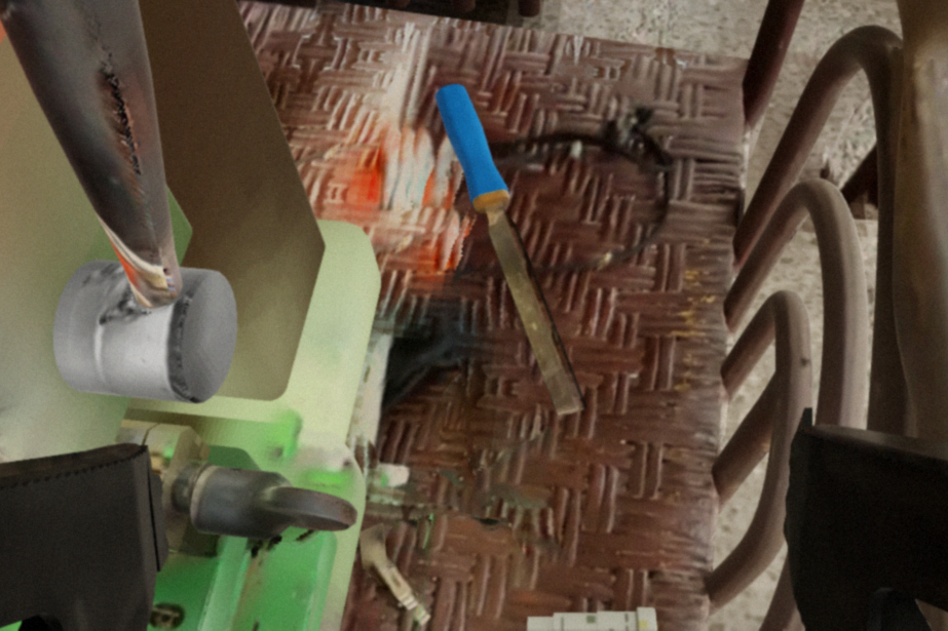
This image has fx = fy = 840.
<question>How would the gripper need to translate, in its own coordinates, for its tips to touch the small beige bent strip at <410, 598>? Use millimeters.</question>
<answer>Left by 44 mm, then down by 206 mm, then forward by 265 mm</answer>
<question>Nearest to the fingers out of the spot at <10, 4> and the spot at <310, 562>?</question>
<answer>The spot at <10, 4></answer>
<question>Checking: how far is the spot at <236, 289> from my camera right now? Use millimeters.</question>
<answer>339 mm</answer>
<question>Is the gripper to the left of the spot at <236, 289> in the image? (Y/N)</question>
<answer>N</answer>
